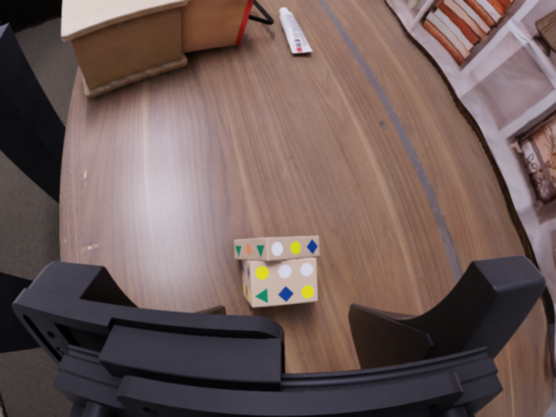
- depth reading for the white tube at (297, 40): 406 millimetres
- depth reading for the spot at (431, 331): 67 millimetres
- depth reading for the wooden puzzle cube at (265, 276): 222 millimetres
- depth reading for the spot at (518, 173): 380 millimetres
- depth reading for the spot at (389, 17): 554 millimetres
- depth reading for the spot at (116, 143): 292 millimetres
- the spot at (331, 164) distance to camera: 348 millimetres
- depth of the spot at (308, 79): 394 millimetres
